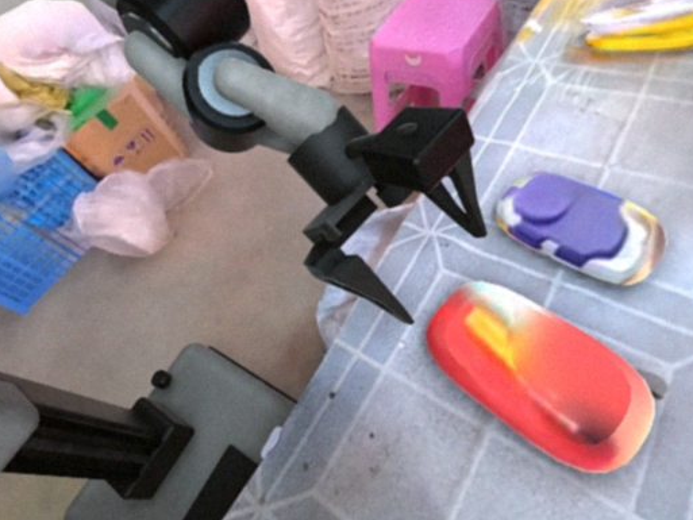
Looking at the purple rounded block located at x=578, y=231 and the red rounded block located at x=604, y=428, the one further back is the purple rounded block.
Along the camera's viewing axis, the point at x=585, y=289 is 0.339 m out.
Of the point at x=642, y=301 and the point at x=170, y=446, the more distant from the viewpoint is the point at x=170, y=446.
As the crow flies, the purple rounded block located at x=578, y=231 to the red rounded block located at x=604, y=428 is 0.151 m.
